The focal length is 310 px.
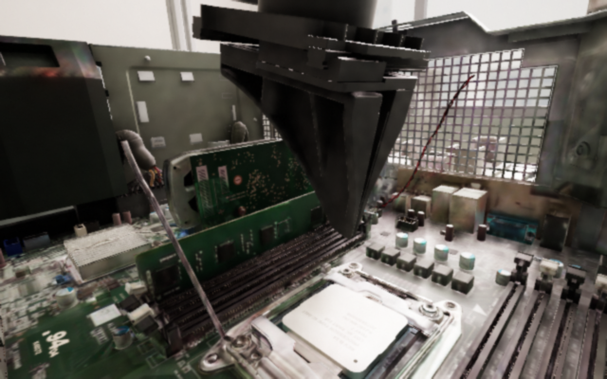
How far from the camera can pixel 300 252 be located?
0.645 ft

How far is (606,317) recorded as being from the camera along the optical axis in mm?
133

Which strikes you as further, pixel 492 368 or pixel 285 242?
pixel 285 242

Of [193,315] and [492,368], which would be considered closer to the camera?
[492,368]

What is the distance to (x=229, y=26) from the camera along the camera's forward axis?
0.476ft

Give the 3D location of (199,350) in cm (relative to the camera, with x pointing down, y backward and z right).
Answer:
(6.7, -13.1, -4.3)

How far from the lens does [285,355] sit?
0.384ft

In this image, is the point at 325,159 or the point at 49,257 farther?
the point at 49,257

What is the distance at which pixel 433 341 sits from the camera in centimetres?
12.4

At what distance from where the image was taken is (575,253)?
0.196m

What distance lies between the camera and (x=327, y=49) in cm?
11.0

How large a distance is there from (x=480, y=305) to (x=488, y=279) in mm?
26

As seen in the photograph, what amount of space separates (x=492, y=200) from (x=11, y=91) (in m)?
0.338

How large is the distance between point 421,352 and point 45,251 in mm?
252

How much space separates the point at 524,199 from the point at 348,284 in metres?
0.148

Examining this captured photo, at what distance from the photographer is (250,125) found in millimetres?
368

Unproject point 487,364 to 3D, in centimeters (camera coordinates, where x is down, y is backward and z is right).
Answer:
(6.7, -11.8, 7.0)

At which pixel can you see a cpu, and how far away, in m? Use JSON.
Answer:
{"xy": [333, 325], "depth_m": 0.131}
